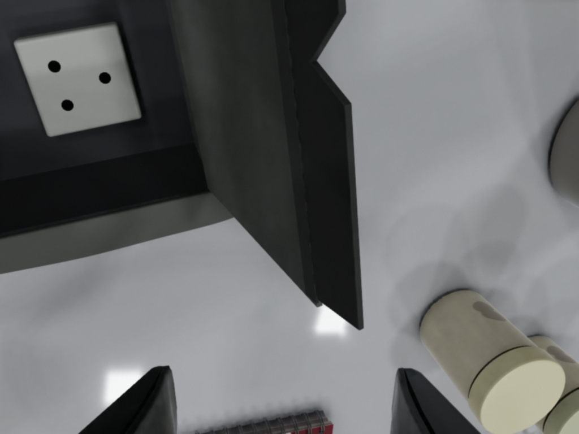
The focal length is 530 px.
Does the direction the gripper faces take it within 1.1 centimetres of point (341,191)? no
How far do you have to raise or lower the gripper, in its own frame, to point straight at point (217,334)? 11.5 centimetres down
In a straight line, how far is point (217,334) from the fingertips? ~20.1 centimetres
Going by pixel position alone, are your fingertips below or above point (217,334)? below
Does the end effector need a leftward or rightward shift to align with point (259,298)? left
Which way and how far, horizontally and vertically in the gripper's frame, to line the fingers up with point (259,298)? 1.5 centimetres left, 9.6 centimetres down
